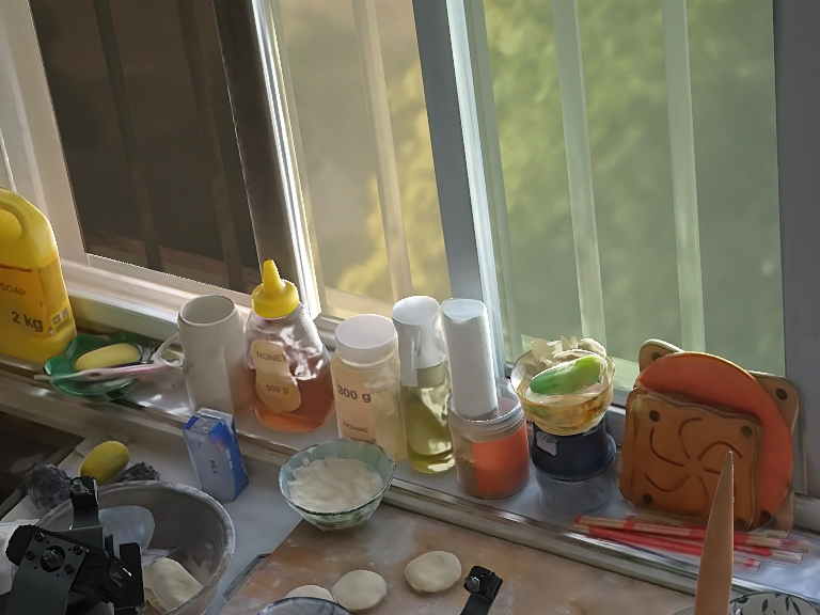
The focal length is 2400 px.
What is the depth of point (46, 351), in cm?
295.5
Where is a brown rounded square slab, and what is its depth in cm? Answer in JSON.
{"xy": [626, 459], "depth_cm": 260.2}
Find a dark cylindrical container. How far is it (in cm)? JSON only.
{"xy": [570, 483], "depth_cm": 258.8}
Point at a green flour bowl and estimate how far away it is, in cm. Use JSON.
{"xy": [353, 488], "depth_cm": 267.9}
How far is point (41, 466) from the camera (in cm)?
281.6
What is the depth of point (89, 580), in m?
1.765
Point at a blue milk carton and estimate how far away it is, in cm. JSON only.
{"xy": [218, 469], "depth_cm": 274.6}
